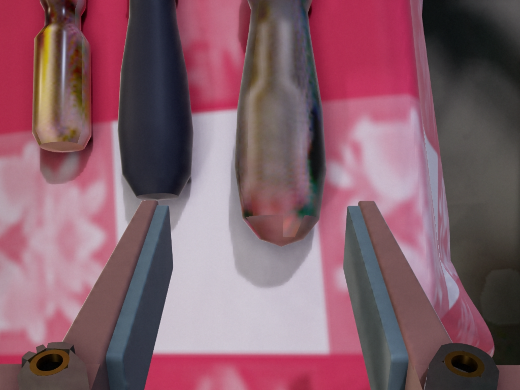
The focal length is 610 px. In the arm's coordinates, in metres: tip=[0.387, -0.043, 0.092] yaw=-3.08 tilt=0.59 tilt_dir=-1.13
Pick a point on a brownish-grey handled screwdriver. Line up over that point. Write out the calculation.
Brownish-grey handled screwdriver: pixel (270, 122)
Going straight down, the gripper lands at: (299, 239)
Gap right in the image ≈ -0.007 m
Gap up in the image ≈ 0.042 m
Image right, in the arm's axes = (cos(yaw), sin(yaw)) = (cos(-3.08), sin(-3.08)) = (-0.998, -0.062)
Image up, in the arm's axes = (-sin(yaw), cos(yaw)) = (0.062, -0.998)
Move = gap right × image right + gap up × image up = -0.007 × (-0.998, -0.062) + 0.042 × (0.062, -0.998) = (0.010, -0.041) m
Target = tip + move = (0.387, -0.043) + (0.010, -0.041) = (0.397, -0.084) m
Distance to move = √(0.010² + (-0.041)²) = 0.042 m
Lined up before the move (within 0.02 m)? 0.042 ≥ 0.02, so no
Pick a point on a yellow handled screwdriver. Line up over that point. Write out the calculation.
Yellow handled screwdriver: pixel (53, 130)
Going straight down, the gripper lands at: (299, 239)
Gap right in the image ≈ -0.102 m
Gap up in the image ≈ 0.045 m
Image right, in the arm's axes = (cos(yaw), sin(yaw)) = (cos(-3.08), sin(-3.08)) = (-0.998, -0.062)
Image up, in the arm's axes = (-sin(yaw), cos(yaw)) = (0.062, -0.998)
Move = gap right × image right + gap up × image up = -0.102 × (-0.998, -0.062) + 0.045 × (0.062, -0.998) = (0.105, -0.039) m
Target = tip + move = (0.387, -0.043) + (0.105, -0.039) = (0.492, -0.082) m
Distance to move = √(0.105² + (-0.039)²) = 0.112 m
Lined up before the move (within 0.02 m)? 0.112 ≥ 0.02, so no
